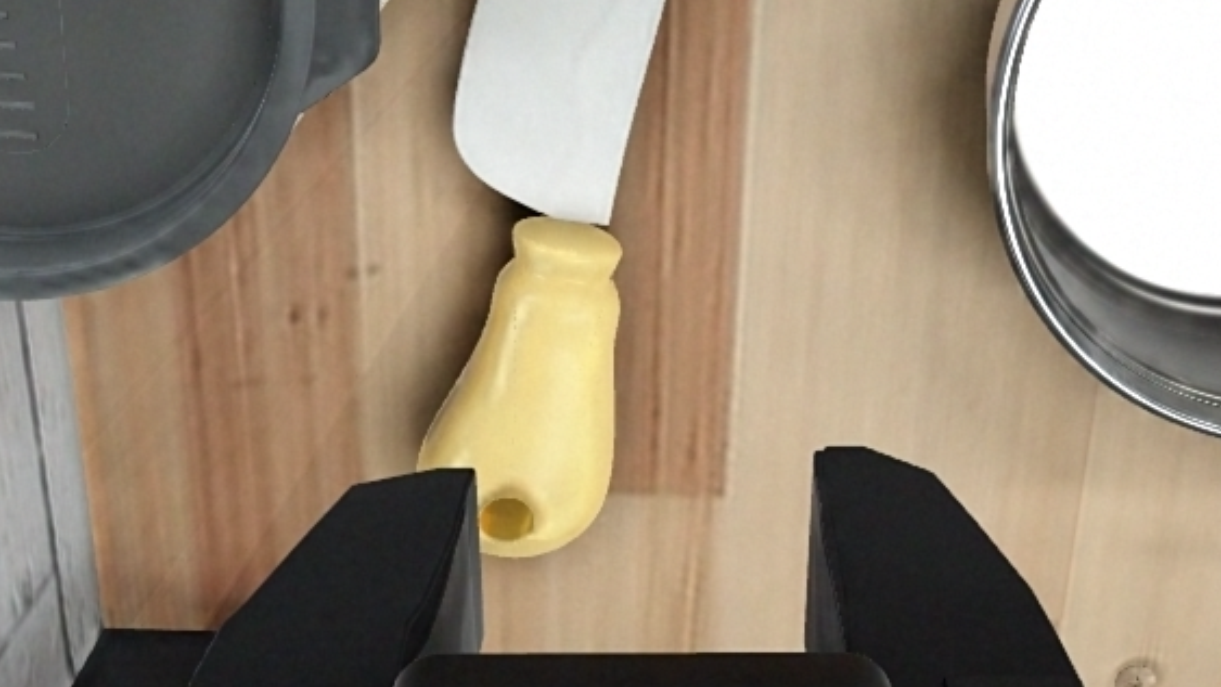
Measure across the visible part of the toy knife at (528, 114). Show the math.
Real size ≈ 2.5 cm
Edge pixels: (455, 103), (628, 131)
Size in the image = sqrt((628 - 455)^2 + (131 - 103)^2) = 175 px
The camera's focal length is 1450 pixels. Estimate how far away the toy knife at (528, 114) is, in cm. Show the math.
Distance from the camera = focal length * real size / size in the image = 1450 * 2.5 / 175 = 20.7 cm
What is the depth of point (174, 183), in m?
0.143
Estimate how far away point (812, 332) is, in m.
0.231
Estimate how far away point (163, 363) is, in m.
0.233
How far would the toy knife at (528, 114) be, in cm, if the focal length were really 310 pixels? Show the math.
Distance from the camera = focal length * real size / size in the image = 310 * 2.5 / 175 = 4.4 cm
